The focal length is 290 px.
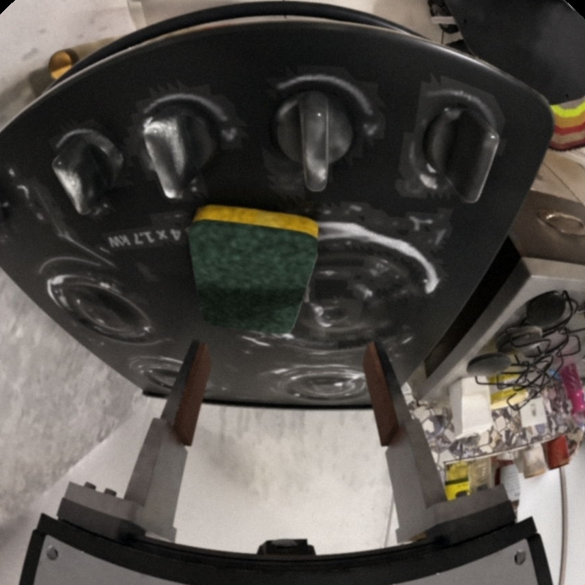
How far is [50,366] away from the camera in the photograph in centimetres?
40.8

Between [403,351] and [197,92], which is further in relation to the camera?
[403,351]

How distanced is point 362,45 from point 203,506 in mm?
852

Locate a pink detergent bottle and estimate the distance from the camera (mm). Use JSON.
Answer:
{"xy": [575, 390], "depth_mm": 529}

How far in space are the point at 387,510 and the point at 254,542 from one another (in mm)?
341

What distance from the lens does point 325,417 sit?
0.709 meters

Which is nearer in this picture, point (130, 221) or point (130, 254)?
point (130, 221)

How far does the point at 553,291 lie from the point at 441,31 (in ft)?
2.893

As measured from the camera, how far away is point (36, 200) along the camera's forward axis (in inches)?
5.76

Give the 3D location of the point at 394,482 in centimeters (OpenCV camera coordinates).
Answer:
(3.8, 6.9, 8.3)

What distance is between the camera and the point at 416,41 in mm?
81

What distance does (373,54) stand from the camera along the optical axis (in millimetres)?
89

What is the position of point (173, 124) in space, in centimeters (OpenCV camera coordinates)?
(-5.3, -7.6, 10.5)

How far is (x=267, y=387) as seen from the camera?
1.383 feet

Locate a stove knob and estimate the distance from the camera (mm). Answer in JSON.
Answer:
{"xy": [186, 129], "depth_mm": 116}

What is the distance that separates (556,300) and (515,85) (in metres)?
0.387

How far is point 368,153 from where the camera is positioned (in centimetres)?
13.1

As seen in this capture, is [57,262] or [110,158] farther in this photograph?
[57,262]

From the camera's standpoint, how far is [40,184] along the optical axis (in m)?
0.136
